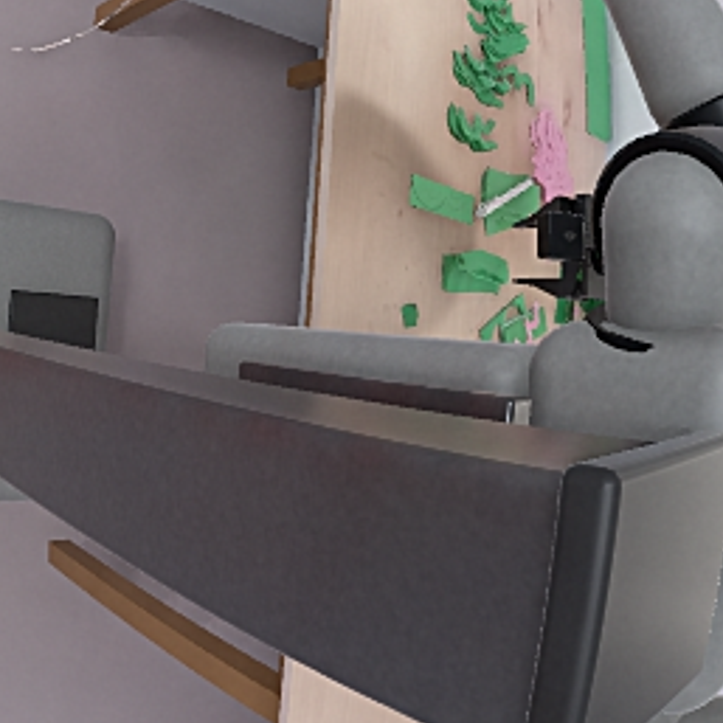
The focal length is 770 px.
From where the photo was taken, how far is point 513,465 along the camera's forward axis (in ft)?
0.785

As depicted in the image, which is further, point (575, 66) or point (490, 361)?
point (575, 66)

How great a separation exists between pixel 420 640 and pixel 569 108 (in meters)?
1.025

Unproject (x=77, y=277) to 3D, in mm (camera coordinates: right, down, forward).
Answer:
(-442, -125, 1145)

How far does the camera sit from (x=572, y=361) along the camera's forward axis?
0.379 metres

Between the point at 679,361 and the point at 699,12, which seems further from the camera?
the point at 699,12

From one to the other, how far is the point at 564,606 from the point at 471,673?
0.154 ft

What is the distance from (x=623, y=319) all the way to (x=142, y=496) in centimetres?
26.0

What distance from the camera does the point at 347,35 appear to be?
770 millimetres

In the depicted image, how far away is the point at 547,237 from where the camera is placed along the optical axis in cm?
66.9

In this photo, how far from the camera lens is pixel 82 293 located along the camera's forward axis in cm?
115.5

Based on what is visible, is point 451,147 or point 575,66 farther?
point 575,66

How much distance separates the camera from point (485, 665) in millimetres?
239

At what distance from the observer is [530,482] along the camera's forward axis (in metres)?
0.231

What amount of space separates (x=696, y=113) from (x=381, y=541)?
1.038 feet

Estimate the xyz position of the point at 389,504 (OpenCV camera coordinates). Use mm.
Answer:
(10, 51, 270)

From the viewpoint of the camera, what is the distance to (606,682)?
221 millimetres
